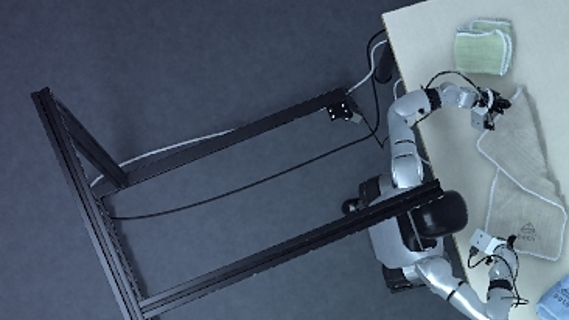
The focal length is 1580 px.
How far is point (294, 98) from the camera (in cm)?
517.1
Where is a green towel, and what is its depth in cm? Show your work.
Position in the image: (482, 38)
Edge pixels: (452, 44), (512, 48)
Size in pixels = sqrt((512 - 452)**2 + (48 - 44)**2) = 60 px
Physical size ~ 17.0 cm
Depth = focal length * physical size / size in pixels = 1580 * 17.0 / 60 = 447.7 cm
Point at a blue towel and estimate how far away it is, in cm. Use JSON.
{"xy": [555, 302], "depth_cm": 439.5}
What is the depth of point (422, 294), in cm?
517.3
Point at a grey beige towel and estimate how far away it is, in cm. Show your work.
Position in the image: (521, 171)
Edge pixels: (513, 94), (528, 254)
Size in pixels = sqrt((528 - 513)**2 + (254 - 94)**2) = 161 px
Physical size ~ 44.8 cm
Depth = focal length * physical size / size in pixels = 1580 * 44.8 / 161 = 439.7 cm
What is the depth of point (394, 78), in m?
5.21
